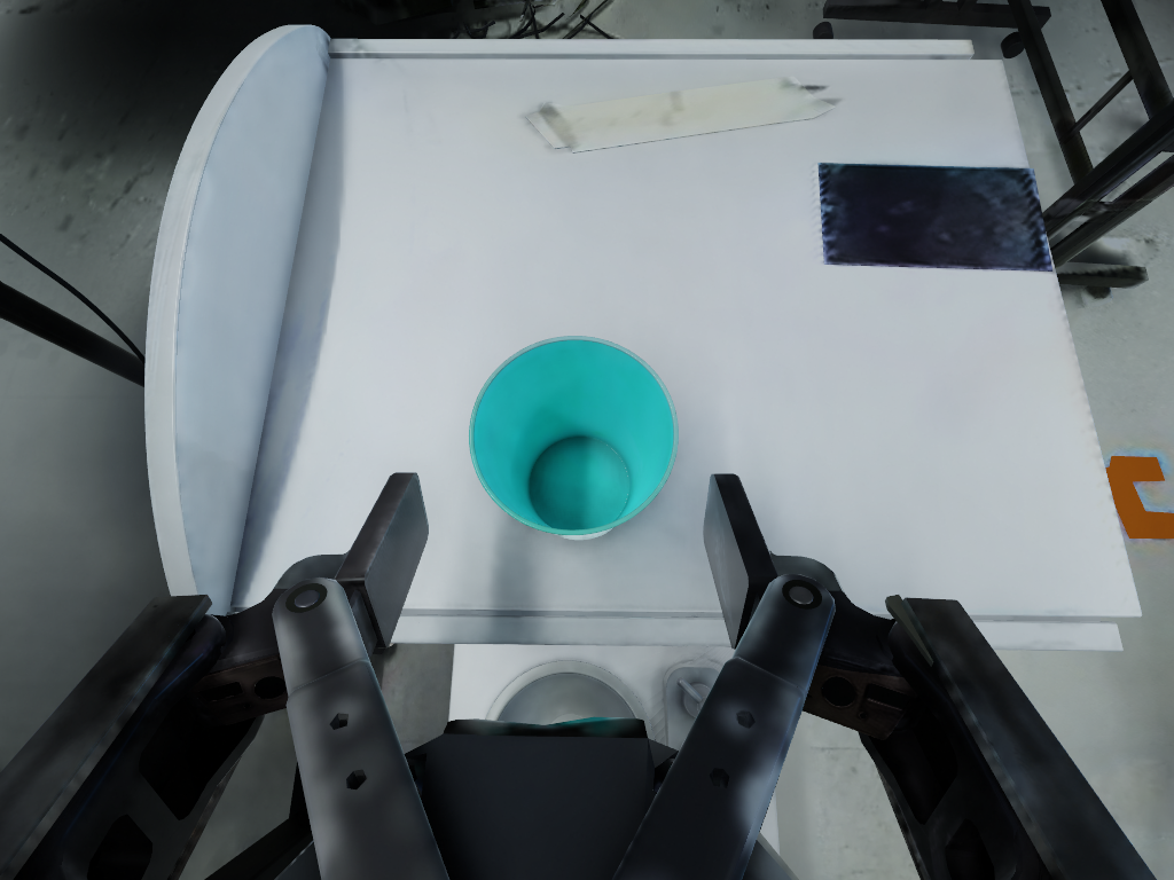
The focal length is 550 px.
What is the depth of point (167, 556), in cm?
16.4
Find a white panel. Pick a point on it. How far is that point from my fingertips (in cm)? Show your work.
Where the fingertips would meet: pixel (568, 484), depth ≈ 15.0 cm
White panel: pixel (261, 162), depth ≈ 19.8 cm
Ahead = object depth - fingertip depth = 19.8 - 15.0 = 4.8 cm
Right of the fingertips ≈ -11.2 cm
Down from the fingertips ≈ -11.2 cm
Total distance = √(ahead² + right² + down²) = √(4.8² + (-11.2)² + (-11.2)²) = 16.6 cm
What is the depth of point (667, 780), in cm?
6.9
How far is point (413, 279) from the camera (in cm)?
21.6
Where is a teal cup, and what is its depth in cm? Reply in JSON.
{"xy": [565, 456], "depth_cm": 19.3}
